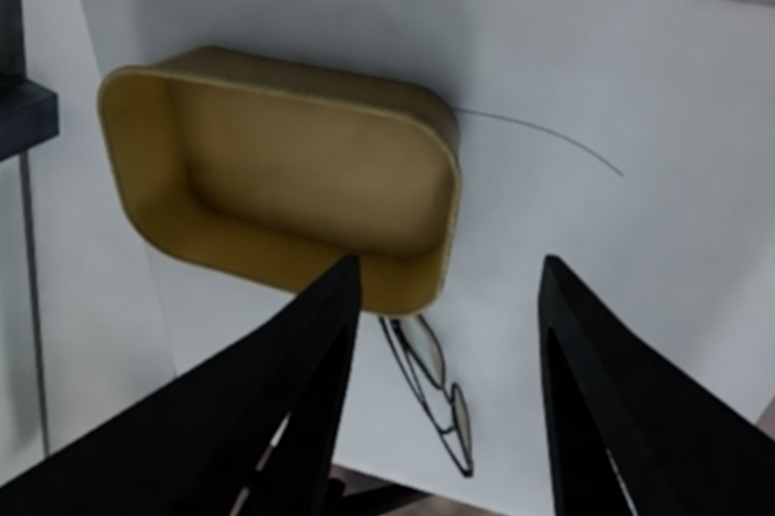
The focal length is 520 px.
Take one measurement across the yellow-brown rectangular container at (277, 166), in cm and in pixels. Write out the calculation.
Actual span ≈ 17.3 cm
Edges: (104, 144), (457, 211)
Span in pixels = √((457 - 104)² + (211 - 144)²) = 359 px
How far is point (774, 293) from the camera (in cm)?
25.7
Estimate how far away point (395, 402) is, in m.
0.370
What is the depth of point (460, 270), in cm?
29.5
